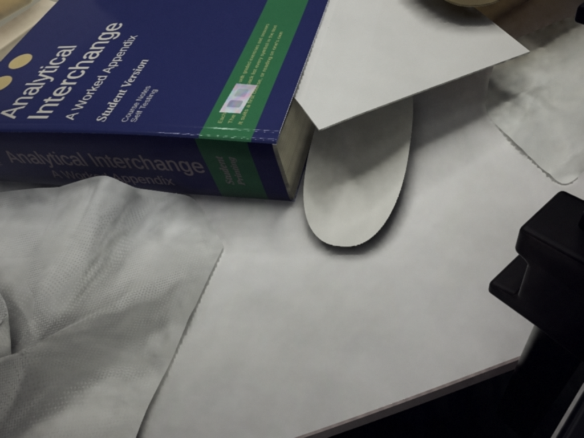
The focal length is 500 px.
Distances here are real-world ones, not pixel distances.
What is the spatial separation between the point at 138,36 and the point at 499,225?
271 millimetres

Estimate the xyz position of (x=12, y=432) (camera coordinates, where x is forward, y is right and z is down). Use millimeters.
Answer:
(224, -124, 95)

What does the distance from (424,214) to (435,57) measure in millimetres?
96

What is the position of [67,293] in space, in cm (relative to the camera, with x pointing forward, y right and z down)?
(27.6, -12.3, 4.1)

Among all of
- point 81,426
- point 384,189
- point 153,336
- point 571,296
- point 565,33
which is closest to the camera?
point 571,296

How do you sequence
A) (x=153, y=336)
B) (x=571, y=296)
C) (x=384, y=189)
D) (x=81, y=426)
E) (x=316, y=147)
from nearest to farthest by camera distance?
(x=571, y=296) → (x=81, y=426) → (x=153, y=336) → (x=384, y=189) → (x=316, y=147)

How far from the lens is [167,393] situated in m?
0.241

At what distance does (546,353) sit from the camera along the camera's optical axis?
0.188 m

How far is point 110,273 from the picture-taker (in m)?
0.291

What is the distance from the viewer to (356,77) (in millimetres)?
290

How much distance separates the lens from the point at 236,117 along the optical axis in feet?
0.913

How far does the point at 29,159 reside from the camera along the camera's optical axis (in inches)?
12.99

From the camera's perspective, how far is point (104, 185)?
30.3 centimetres

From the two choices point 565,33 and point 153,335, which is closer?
point 153,335

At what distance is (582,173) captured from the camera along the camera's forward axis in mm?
273

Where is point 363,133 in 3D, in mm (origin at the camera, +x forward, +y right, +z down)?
(322, 45, -55)

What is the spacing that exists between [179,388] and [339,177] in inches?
5.79

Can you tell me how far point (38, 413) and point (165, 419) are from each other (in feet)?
0.184

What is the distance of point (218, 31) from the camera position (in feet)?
1.115

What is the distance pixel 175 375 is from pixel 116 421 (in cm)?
3.2

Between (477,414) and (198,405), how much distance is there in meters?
0.782

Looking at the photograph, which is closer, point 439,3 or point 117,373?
point 117,373
